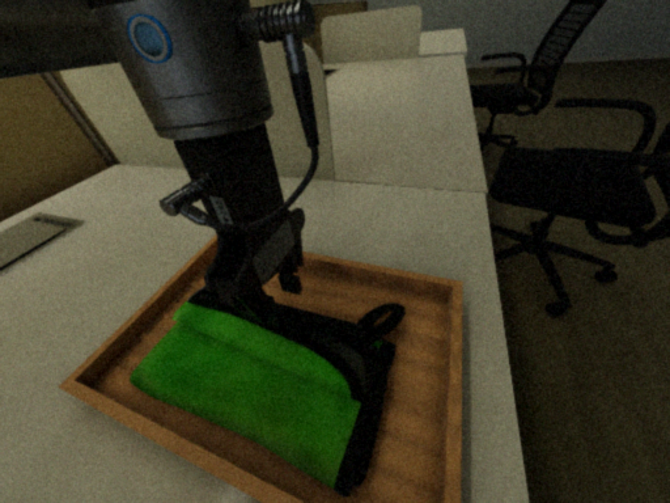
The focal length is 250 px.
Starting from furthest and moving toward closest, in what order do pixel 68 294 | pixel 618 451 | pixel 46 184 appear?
pixel 618 451
pixel 46 184
pixel 68 294

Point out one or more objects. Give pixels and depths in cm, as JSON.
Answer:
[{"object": "green cloth", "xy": [289, 404], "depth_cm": 18.0}, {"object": "wooden tray wall", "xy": [384, 273], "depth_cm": 25.0}]

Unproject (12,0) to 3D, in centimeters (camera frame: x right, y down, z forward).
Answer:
(-12.5, -9.7, 9.7)

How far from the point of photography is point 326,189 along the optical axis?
0.429 meters

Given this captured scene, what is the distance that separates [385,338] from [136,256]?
1.145ft

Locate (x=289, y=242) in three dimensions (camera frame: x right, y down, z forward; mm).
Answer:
(-34, -6, 192)

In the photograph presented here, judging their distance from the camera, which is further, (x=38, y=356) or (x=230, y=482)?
(x=38, y=356)

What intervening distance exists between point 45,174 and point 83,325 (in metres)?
0.480

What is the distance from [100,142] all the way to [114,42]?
2.389 ft

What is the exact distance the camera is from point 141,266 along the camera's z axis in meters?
0.330

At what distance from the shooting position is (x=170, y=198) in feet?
0.357

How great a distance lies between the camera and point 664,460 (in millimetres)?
746

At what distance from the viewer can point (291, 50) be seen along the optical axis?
3.66 inches

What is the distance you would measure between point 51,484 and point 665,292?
1.931 m

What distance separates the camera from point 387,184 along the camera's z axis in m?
0.442

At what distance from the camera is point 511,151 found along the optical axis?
1.160 meters

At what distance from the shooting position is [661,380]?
89.1 centimetres

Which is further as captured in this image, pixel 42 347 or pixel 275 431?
pixel 42 347
